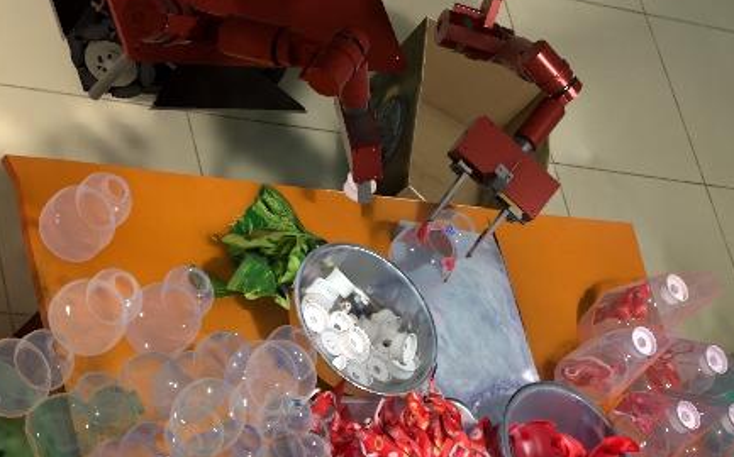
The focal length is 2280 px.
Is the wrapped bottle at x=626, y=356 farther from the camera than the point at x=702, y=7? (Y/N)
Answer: N.
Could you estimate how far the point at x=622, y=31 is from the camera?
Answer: 4.71 metres.
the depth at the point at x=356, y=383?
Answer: 3.25 metres.
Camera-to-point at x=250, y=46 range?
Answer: 3.21 metres.
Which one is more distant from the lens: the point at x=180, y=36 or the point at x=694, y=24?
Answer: The point at x=694, y=24.
